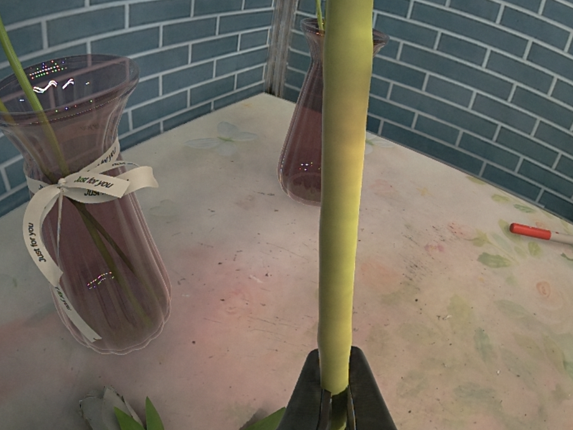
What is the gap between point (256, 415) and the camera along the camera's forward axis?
25.5 cm

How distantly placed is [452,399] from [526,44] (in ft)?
1.768

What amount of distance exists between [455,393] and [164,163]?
45.5cm

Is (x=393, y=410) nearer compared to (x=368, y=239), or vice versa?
(x=393, y=410)

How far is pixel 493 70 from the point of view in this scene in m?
0.519

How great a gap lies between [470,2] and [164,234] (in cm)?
57.6

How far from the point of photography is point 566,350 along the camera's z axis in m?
0.303

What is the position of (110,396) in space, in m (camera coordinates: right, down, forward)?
(-0.126, 0.126, 0.218)

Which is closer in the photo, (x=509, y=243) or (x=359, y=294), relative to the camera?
(x=359, y=294)

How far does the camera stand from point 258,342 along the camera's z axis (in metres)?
0.308

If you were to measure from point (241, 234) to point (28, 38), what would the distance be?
35.3cm

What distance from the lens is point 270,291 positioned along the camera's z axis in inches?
13.86

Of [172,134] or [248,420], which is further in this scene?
[172,134]

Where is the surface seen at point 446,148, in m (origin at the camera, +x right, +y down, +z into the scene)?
(0.302, -0.126, 0.646)

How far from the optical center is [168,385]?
0.870ft

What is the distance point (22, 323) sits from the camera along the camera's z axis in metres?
0.280

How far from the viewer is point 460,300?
359mm
